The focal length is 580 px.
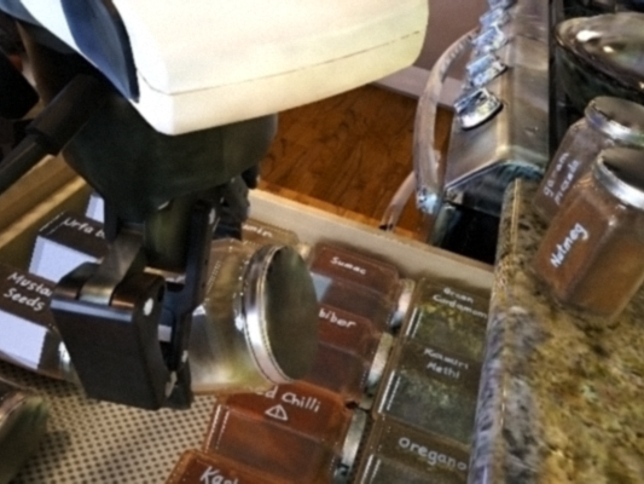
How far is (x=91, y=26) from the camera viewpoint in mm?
119

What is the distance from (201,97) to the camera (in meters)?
0.104

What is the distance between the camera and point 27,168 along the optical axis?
14.0 cm

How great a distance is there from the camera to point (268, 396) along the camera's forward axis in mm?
401

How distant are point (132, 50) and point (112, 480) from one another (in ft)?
1.251

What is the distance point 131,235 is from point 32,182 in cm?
35.3

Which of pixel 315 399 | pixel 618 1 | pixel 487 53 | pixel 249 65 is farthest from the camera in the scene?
pixel 618 1

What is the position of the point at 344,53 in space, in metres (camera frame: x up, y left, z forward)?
(0.037, -0.005, 0.114)

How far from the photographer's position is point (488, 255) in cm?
59.3

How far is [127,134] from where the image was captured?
16.8cm

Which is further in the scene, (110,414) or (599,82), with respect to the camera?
(599,82)

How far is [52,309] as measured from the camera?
174mm

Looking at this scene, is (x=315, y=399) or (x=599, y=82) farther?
(x=599, y=82)

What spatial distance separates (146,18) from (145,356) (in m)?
0.117

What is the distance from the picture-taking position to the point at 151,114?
0.108 metres

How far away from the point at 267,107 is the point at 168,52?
2.2cm

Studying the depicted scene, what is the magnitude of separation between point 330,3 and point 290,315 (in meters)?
0.174

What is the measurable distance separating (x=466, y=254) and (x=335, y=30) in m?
0.515

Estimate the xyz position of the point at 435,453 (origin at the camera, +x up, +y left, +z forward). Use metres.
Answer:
(-0.145, -0.078, 0.399)

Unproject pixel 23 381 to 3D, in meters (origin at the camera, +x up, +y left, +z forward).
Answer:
(-0.108, 0.230, 0.458)

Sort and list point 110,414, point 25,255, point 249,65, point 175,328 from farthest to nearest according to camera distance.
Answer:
point 25,255 → point 110,414 → point 175,328 → point 249,65

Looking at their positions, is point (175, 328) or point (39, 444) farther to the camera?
point (39, 444)

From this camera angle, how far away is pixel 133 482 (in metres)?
0.411
